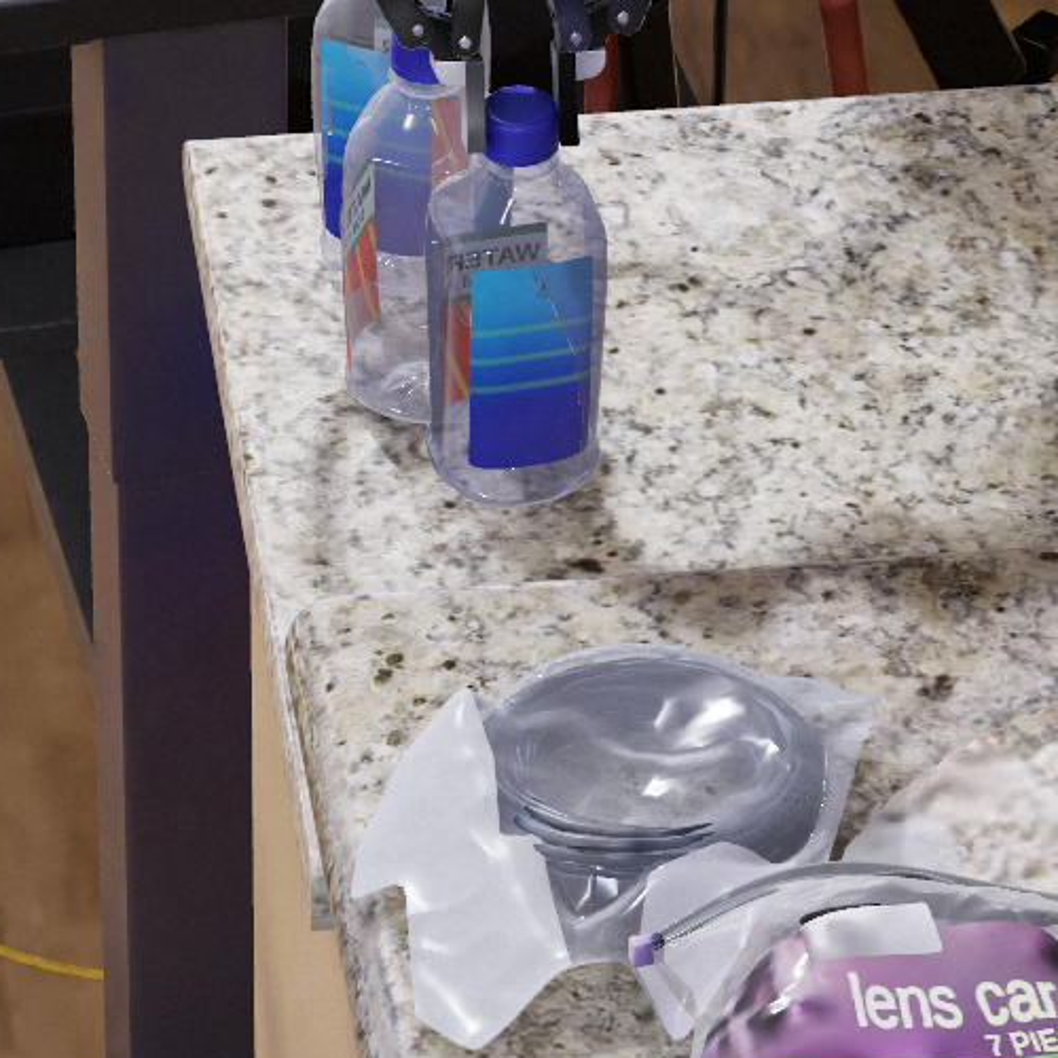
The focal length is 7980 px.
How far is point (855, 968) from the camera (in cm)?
269.2
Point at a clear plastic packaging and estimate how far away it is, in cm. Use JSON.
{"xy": [663, 741], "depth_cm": 286.1}
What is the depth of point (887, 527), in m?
3.19
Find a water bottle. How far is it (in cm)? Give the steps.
Pixel: (530, 432)
Endpoints: (427, 329), (605, 329)
Span in pixels = 605 - 427 = 178 px
Real span ~ 7.2 cm
Distance = focal length * real span / span in pixels = 7980 * 7.2 / 178 = 322.8 cm
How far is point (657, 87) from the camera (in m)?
3.60
